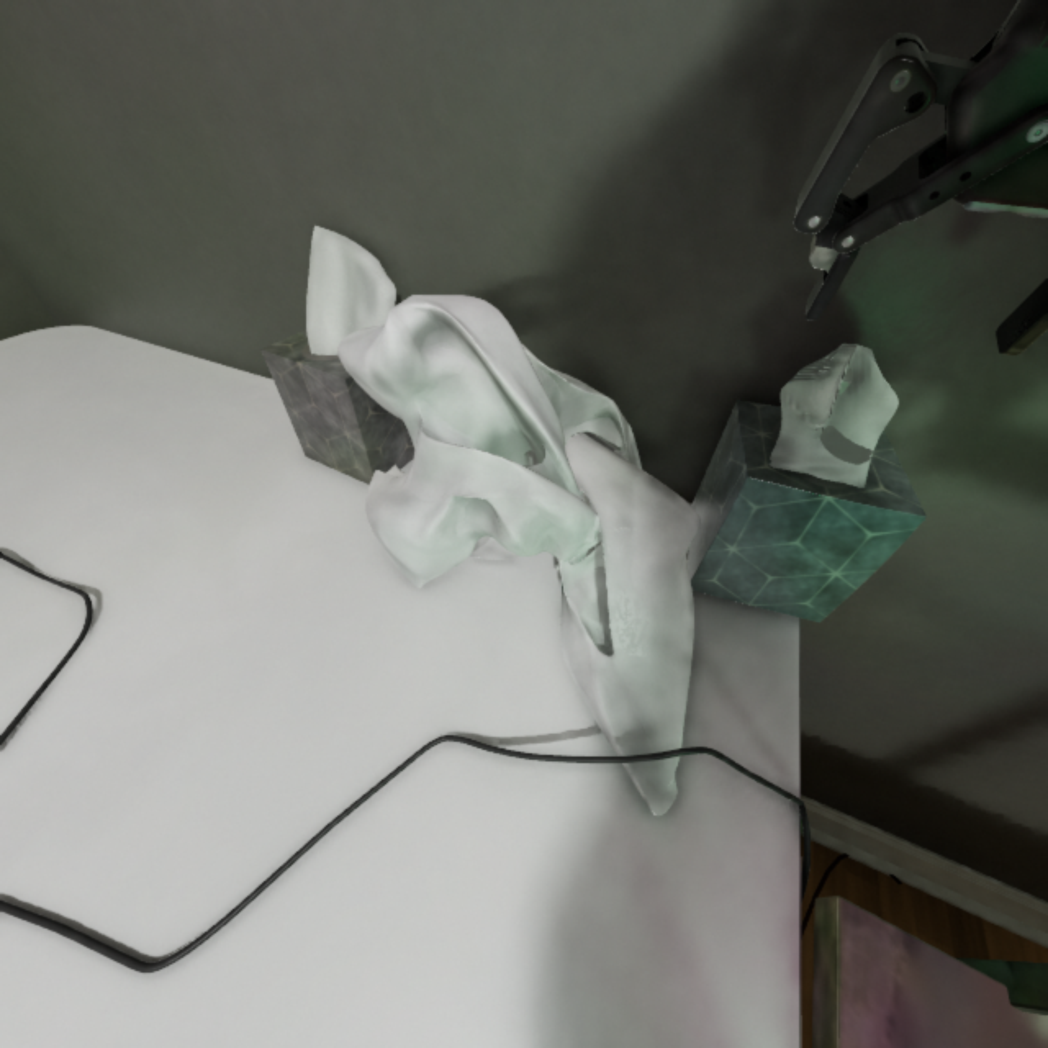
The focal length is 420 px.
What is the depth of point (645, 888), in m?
0.24
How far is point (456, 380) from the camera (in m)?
0.29
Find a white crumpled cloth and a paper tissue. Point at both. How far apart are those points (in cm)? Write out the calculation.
White crumpled cloth: at (618, 609), depth: about 30.7 cm
Paper tissue: at (839, 421), depth: about 29.8 cm
Difference in the image plane: about 20.3 cm
Depth difference = 30.7 - 29.8 = 0.9 cm
Total distance = sqrt(difference in the image plane^2 + depth difference^2) = sqrt(20.3^2 + 0.9^2) = 20.3 cm
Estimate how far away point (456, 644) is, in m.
0.34
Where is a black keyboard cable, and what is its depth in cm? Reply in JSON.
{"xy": [100, 947], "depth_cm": 21.5}
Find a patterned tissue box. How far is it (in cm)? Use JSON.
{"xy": [791, 554], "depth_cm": 31.3}
